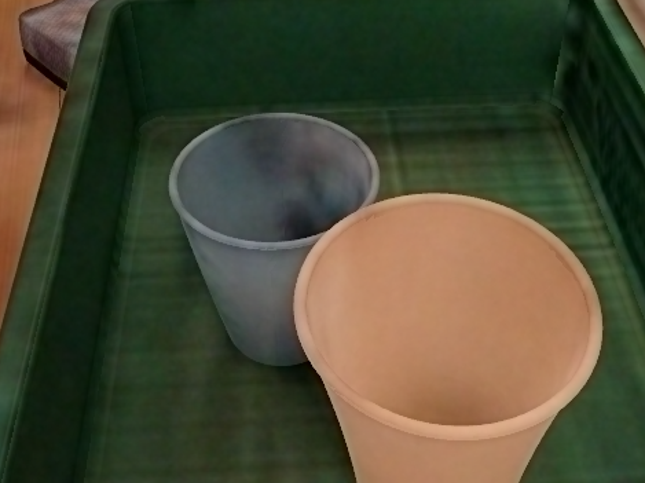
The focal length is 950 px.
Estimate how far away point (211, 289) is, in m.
0.37
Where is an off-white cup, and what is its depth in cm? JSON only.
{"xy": [389, 332], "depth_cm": 32.8}
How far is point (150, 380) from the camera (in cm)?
39.0
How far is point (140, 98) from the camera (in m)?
0.51
